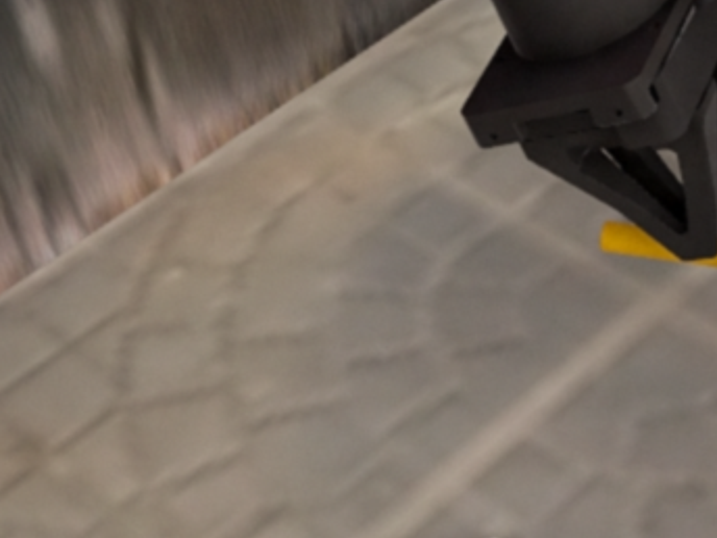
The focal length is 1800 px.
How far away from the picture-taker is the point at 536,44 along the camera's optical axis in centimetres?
57.4

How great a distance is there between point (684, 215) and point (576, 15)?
10.9 cm

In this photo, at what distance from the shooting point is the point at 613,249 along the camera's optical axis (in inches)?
25.48

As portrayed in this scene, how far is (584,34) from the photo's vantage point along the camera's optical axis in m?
0.56

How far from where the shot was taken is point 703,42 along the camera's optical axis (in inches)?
22.88

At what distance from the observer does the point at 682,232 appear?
0.62 meters

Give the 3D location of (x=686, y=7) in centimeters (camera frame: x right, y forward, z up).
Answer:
(10.4, 57.2, 8.3)

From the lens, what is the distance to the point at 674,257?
640mm

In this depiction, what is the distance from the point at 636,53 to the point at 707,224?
88 mm

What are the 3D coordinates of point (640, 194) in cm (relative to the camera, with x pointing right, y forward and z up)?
(9.8, 62.2, 2.6)

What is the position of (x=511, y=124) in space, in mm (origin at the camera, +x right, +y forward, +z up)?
(48, 568, 45)

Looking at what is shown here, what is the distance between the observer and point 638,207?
2.035ft

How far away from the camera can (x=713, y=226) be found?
0.62 m

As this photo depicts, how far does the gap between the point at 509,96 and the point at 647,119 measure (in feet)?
0.15

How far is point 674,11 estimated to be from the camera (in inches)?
22.21
